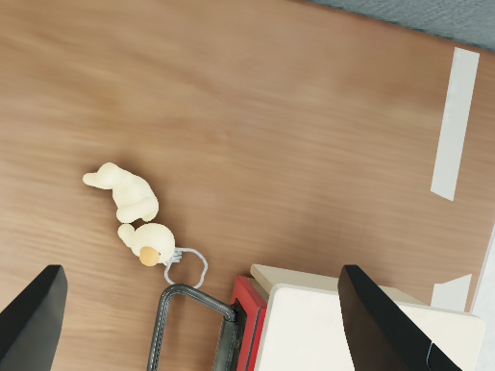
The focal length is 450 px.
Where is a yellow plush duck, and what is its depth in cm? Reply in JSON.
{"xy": [121, 181], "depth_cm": 33.7}
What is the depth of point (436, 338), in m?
0.30
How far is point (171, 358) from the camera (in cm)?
38.7
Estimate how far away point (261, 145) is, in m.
0.37
